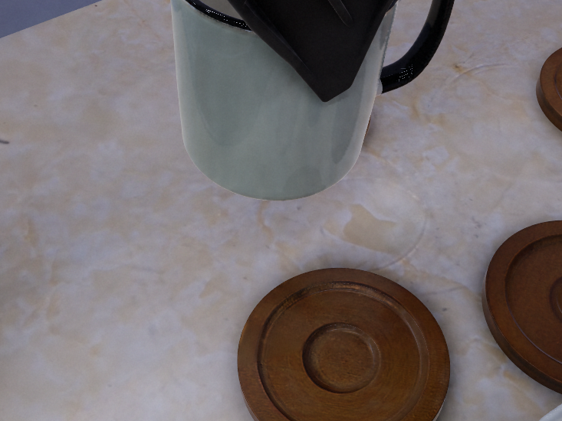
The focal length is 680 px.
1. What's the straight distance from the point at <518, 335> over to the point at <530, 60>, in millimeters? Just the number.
248
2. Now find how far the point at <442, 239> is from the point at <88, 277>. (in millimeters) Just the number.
216
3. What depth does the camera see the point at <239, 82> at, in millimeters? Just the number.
250
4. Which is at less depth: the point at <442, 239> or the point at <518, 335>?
point at <518, 335>
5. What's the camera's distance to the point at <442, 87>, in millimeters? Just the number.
501
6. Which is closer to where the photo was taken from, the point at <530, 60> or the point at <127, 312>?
point at <127, 312>
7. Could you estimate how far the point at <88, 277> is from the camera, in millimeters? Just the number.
407
